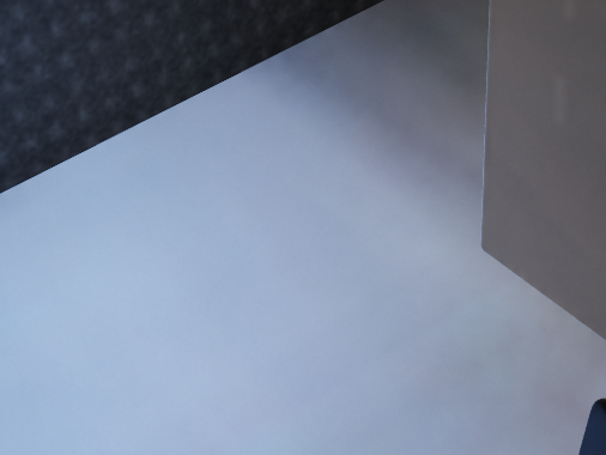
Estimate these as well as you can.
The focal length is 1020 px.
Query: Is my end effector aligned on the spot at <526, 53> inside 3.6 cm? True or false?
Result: false
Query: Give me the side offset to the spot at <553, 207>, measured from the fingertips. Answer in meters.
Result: 0.047 m to the right
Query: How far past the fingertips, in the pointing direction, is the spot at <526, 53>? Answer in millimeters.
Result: approx. 35 mm
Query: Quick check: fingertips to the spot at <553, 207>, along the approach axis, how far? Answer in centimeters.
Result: approx. 3.4 cm
